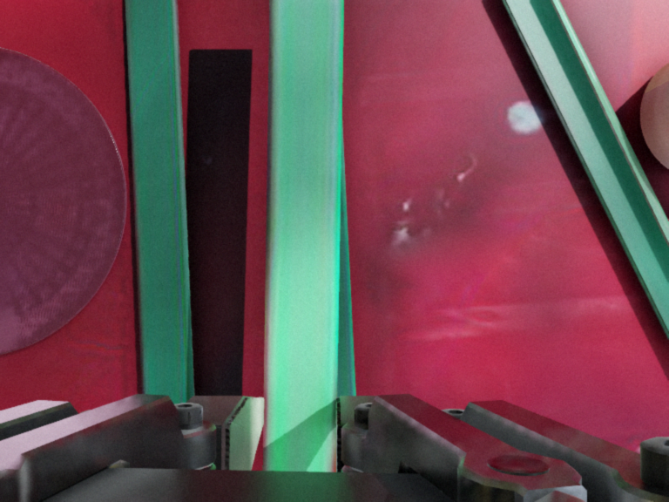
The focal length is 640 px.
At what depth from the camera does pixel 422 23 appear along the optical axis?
0.683 feet

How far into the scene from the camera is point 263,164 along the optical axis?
20.6 centimetres

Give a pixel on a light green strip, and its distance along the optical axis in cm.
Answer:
(288,334), 16.7 cm

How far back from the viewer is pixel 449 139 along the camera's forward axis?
208 millimetres

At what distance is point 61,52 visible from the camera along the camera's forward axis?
8.09 inches

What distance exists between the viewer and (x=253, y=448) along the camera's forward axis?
0.478 feet

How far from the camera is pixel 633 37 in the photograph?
21.0cm

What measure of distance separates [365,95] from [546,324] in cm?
9.5

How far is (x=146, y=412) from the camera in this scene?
8.6 cm

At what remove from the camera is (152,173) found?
0.202 meters

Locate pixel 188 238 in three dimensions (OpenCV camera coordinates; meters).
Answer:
(-0.047, -0.004, 0.205)

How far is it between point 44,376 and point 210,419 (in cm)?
11.5

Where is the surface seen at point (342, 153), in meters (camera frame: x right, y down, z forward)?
(0.003, -0.031, 0.204)

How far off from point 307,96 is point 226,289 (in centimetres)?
7.0

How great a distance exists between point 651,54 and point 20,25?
0.673 feet
